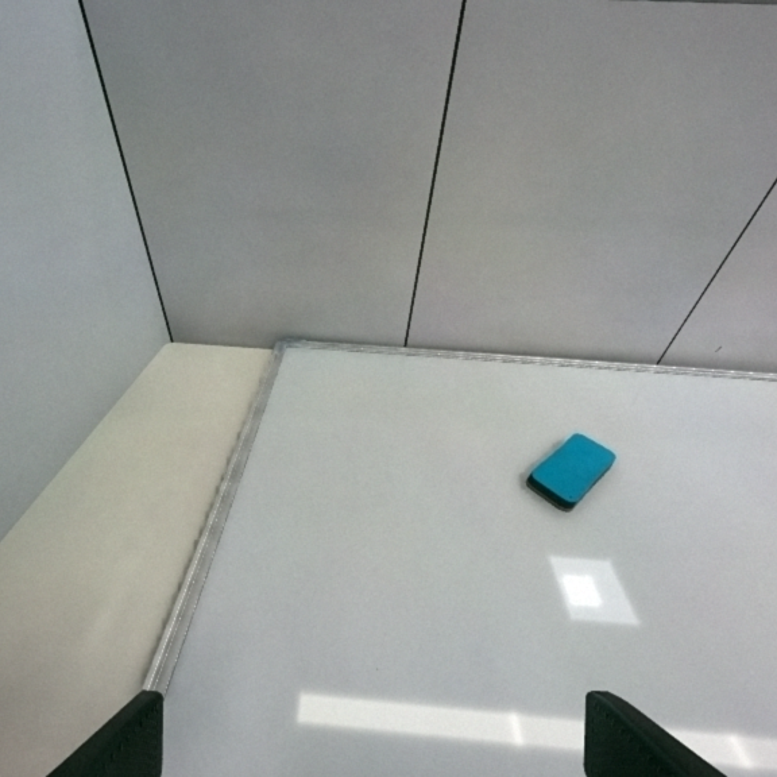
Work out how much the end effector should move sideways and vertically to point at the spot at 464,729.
Shift 3.1 in right and 6.1 in down.
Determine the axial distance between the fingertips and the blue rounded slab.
Approx. 13.1 in.
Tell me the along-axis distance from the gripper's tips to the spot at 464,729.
That'd be 6.6 in.
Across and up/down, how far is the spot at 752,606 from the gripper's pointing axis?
Shift 13.6 in right and 4.4 in down.
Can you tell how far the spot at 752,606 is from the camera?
I'd say 13.3 in.
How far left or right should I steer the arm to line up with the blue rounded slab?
Around 9.5 in right.
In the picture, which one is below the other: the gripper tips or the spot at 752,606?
The gripper tips appear below the spot at 752,606 in the picture.
